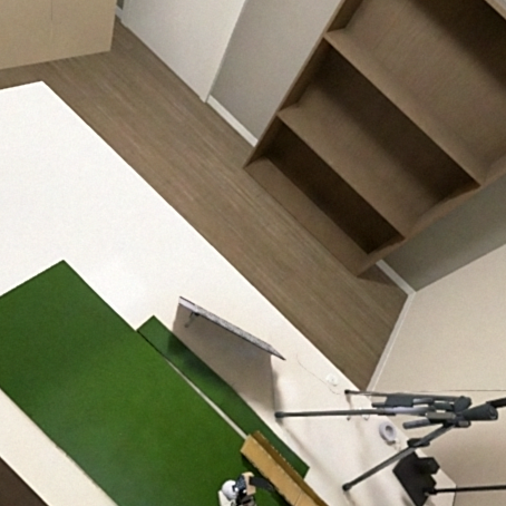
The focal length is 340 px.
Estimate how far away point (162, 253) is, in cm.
109.9
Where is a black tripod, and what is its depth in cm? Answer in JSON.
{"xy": [456, 410], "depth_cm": 69.3}
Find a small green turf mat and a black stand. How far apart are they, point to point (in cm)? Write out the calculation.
Small green turf mat: at (252, 419), depth ≈ 96.5 cm
Black stand: at (418, 490), depth ≈ 108.1 cm
Difference in the image plane ≈ 59.3 cm
Depth difference = 108.1 - 96.5 = 11.6 cm
Distance = √(difference in the image plane² + depth difference²) = √(59.3² + 11.6²) = 60.4 cm
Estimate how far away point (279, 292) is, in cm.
221.6
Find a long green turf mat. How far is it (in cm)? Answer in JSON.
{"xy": [154, 459], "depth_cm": 81.7}
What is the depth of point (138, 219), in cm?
112.2
